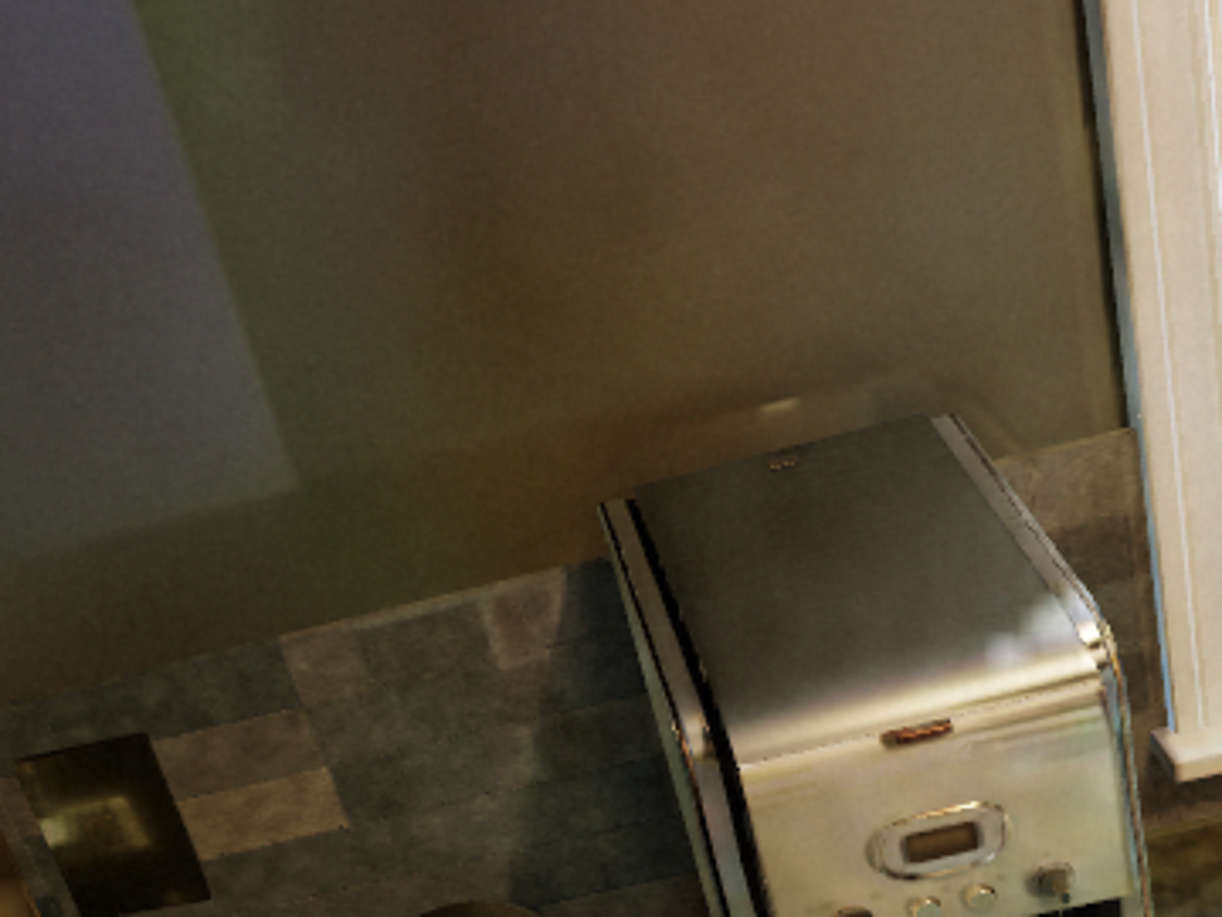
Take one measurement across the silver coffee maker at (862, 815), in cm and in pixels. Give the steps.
Actual size ≈ 20.0 cm
Edges: (696, 862), (1130, 741)
Size in pixels = sqrt((1130 - 696)^2 + (862 - 741)^2) = 451 px
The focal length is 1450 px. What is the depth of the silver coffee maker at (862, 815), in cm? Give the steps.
Depth = focal length * actual size / size in pixels = 1450 * 20.0 / 451 = 64.3 cm
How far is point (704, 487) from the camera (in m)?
0.761
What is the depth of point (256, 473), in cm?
83.8
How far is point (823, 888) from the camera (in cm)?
63.1
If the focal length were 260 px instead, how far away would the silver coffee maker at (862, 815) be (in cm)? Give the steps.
Depth = focal length * actual size / size in pixels = 260 * 20.0 / 451 = 11.5 cm
